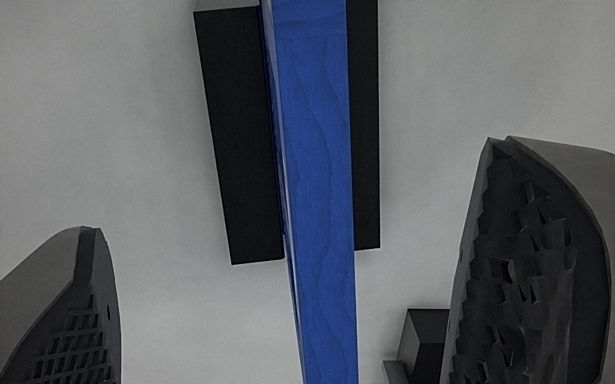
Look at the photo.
1. The spot at pixel column 551, row 296 closer than the spot at pixel column 228, row 185? Return a boolean.
true
2. What's the z-distance of the spot at pixel column 63, row 156 from the camera?
The camera depth at the spot at pixel column 63, row 156 is 24.8 cm.
3. How far off is the spot at pixel column 340, row 311 from whoever took this picture?
The camera is separated from the spot at pixel column 340, row 311 by 16.8 cm.
4. The spot at pixel column 300, row 152 and the spot at pixel column 614, row 71: which of them is farther from the lens?
Measured from the camera, the farther of the spot at pixel column 300, row 152 and the spot at pixel column 614, row 71 is the spot at pixel column 614, row 71.
5. Where along the depth axis is the spot at pixel column 403, row 49, counting from the camera?
In camera coordinates, the spot at pixel column 403, row 49 has a depth of 24.2 cm.
